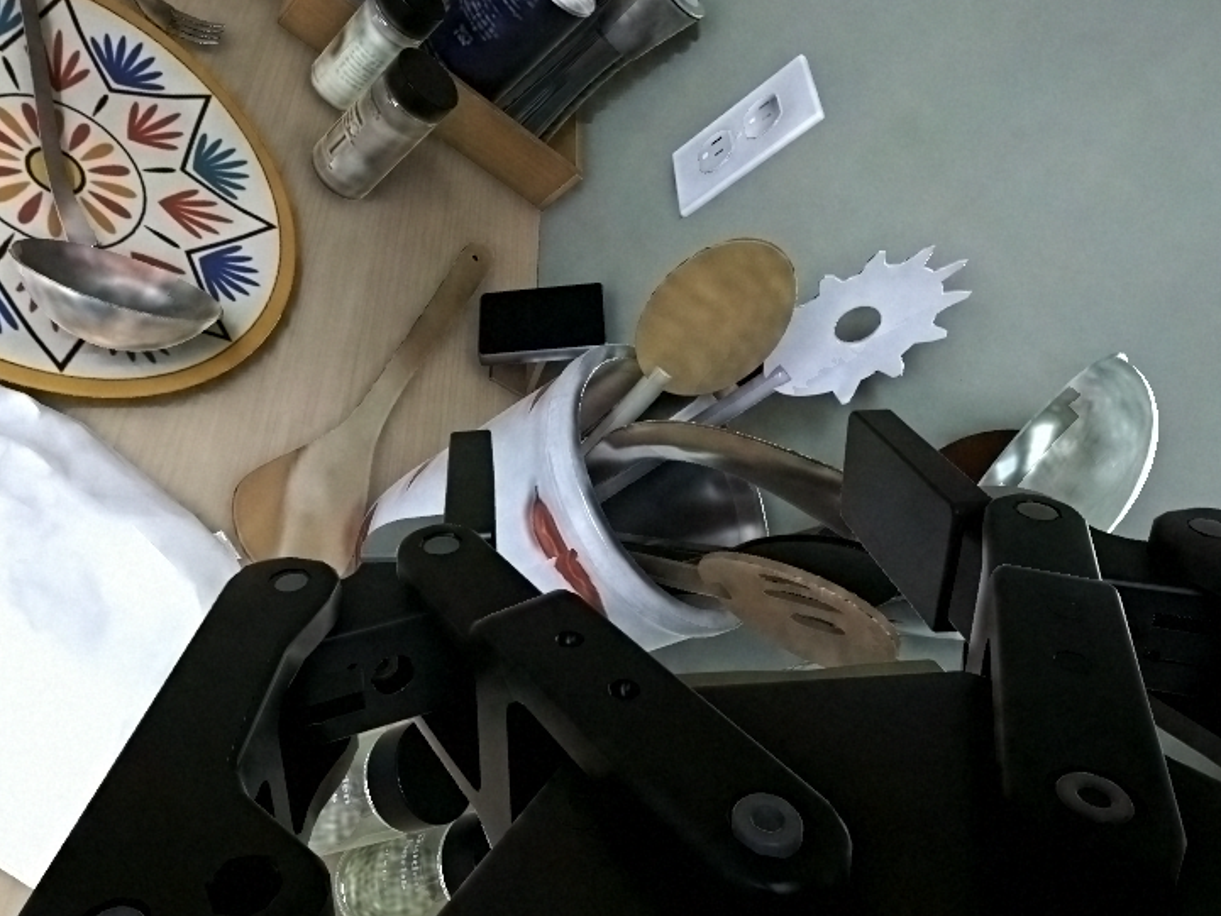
the spice jar at x=385, y=139 end-to-end length:
11.2 cm
closer: the white pasta server at x=906, y=319 or the small black timer at x=568, y=312:
the white pasta server
the wooden spatula at x=295, y=493–the wooden spoon at x=717, y=344 distance:
23.7 cm
